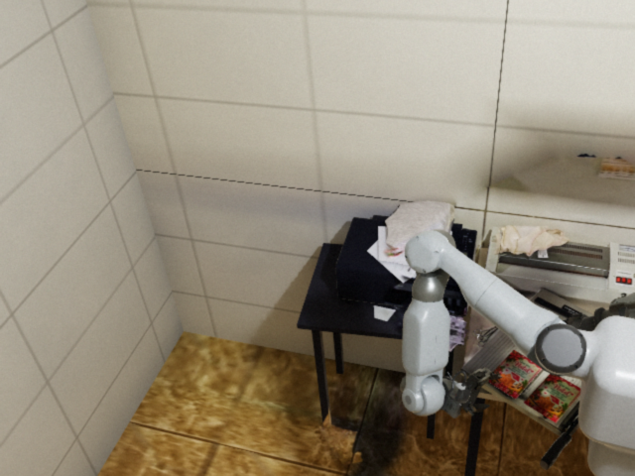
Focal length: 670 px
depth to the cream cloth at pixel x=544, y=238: 2.22 m.
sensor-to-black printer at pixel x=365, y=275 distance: 2.25 m.
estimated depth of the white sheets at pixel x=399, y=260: 2.23 m.
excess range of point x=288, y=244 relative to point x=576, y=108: 0.72 m.
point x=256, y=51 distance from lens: 2.21 m.
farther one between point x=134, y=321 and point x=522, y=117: Point x=134, y=321.
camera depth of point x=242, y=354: 3.19 m.
